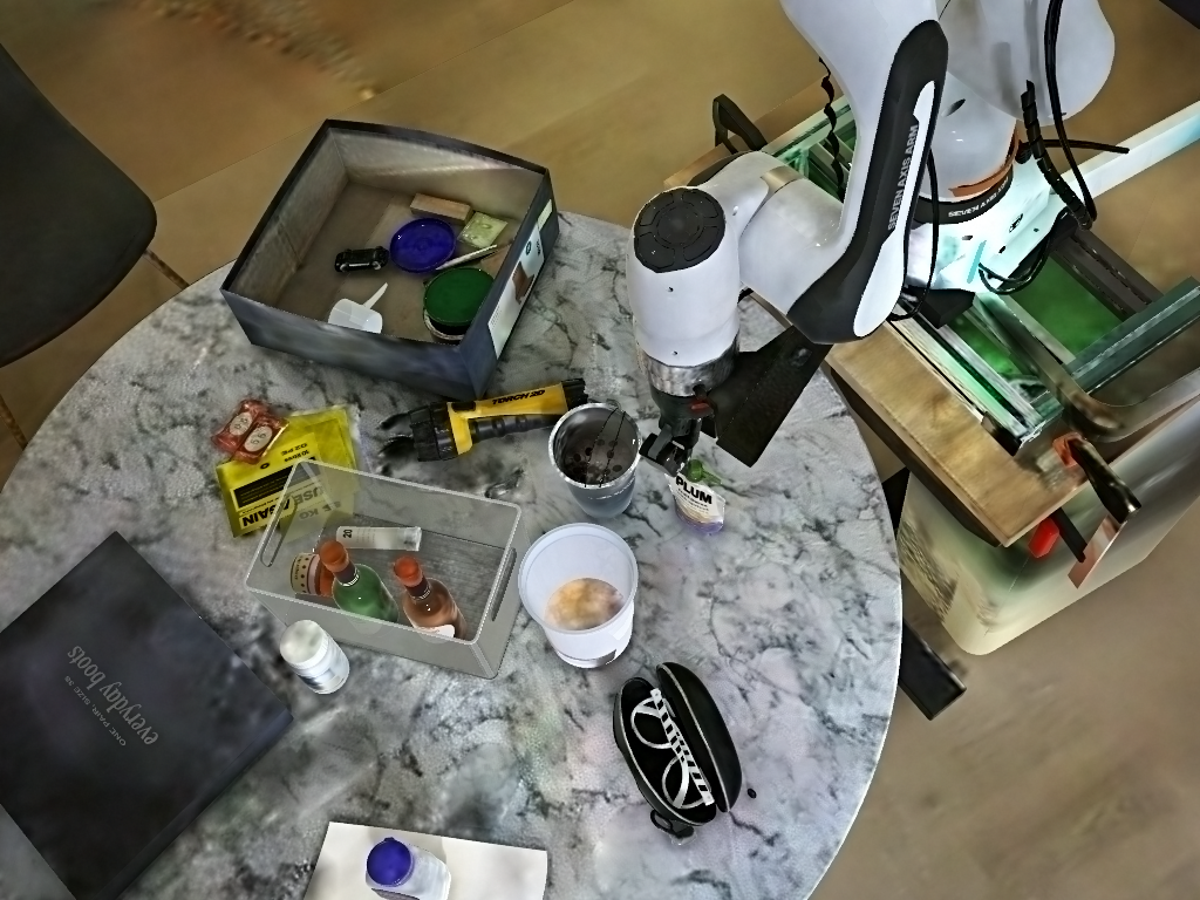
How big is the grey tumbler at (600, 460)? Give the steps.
Real size ≈ 9.3 cm
Endpoints: (548, 451), (636, 467)
Size in the image = √((636 - 548)² + (467 - 451)²) = 89 px
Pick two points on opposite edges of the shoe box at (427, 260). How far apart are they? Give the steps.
Real size ≈ 33.7 cm
Endpoints: (262, 216), (533, 289)
Size in the image = √((533 - 262)² + (289 - 216)²) = 281 px
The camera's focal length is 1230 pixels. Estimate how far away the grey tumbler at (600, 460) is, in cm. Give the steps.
Depth = focal length · real size / size in the image = 1230 · 9.3 / 89 = 128.5 cm
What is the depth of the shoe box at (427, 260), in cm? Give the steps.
Depth = focal length · real size / size in the image = 1230 · 33.7 / 281 = 147.5 cm
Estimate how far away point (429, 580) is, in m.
1.230
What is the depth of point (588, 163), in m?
2.530
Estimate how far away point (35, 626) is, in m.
1.334
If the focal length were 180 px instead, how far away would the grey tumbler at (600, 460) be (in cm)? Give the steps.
Depth = focal length · real size / size in the image = 180 · 9.3 / 89 = 18.8 cm
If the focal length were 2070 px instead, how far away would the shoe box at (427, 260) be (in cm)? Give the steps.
Depth = focal length · real size / size in the image = 2070 · 33.7 / 281 = 248.3 cm
